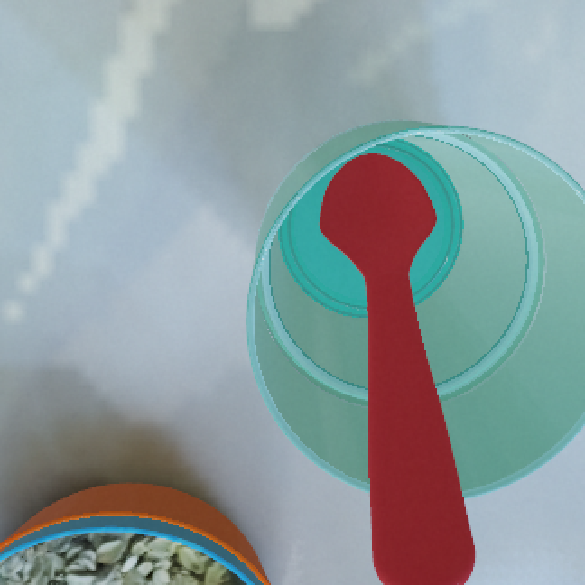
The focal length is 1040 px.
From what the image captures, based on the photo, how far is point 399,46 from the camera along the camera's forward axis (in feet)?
1.159

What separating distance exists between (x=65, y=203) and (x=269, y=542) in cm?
14.2

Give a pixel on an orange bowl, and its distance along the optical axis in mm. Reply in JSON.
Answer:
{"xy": [222, 528], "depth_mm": 358}

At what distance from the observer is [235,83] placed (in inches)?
13.95

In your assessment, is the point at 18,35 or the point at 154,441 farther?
the point at 154,441

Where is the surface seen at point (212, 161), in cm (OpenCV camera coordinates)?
(-2.7, -4.5, 35.9)

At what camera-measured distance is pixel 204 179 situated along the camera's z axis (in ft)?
1.183

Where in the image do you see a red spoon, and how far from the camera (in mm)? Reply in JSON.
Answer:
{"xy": [407, 408], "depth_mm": 244}

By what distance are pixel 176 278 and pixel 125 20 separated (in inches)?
3.52

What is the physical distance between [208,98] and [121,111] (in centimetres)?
2.9

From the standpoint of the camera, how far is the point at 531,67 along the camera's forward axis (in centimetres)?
35.7

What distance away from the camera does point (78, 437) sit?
0.380 m

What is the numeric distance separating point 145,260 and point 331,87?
0.288ft

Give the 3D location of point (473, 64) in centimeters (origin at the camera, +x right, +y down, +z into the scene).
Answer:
(6.3, -8.0, 35.6)

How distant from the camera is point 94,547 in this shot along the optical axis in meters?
0.354

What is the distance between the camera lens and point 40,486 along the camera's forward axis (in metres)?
0.384

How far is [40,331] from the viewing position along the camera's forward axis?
371mm

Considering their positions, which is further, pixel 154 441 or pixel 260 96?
pixel 154 441
